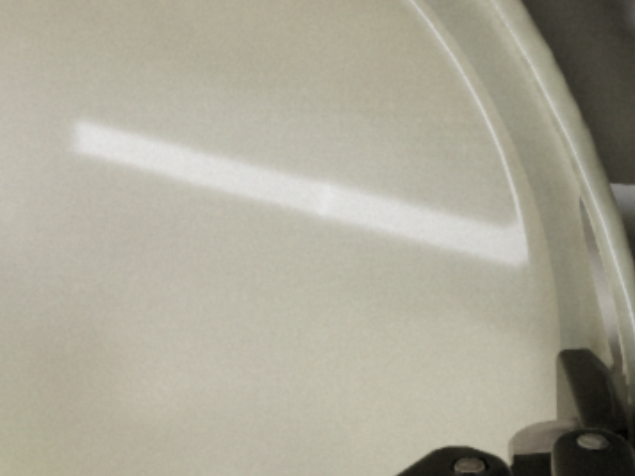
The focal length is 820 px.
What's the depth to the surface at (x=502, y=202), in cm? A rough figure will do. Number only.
17

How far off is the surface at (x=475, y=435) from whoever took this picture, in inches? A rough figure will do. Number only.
7

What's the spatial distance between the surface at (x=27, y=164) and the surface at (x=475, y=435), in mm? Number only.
132

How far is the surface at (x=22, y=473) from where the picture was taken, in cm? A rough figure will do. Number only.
25

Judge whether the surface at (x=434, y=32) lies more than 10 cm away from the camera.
yes

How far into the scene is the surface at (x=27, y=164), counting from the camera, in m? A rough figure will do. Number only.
0.22

